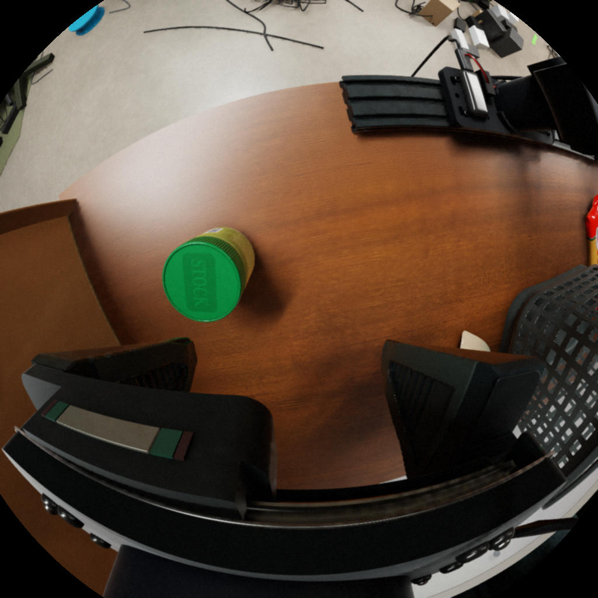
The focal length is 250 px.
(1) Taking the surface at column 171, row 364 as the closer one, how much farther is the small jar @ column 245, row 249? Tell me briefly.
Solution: Looks like 116mm.
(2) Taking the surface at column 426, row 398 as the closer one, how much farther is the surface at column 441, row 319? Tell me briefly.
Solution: Looks like 224mm.
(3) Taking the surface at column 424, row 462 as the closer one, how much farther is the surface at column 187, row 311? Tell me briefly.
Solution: Looks like 121mm.
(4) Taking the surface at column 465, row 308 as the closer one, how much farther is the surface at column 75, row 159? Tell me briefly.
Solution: Looks like 426mm.
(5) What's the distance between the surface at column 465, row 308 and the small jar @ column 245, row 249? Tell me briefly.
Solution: About 302mm apart.
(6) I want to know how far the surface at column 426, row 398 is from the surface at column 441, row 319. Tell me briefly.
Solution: Straight line: 269mm.
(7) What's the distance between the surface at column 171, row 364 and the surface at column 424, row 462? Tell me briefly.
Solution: Close to 109mm.
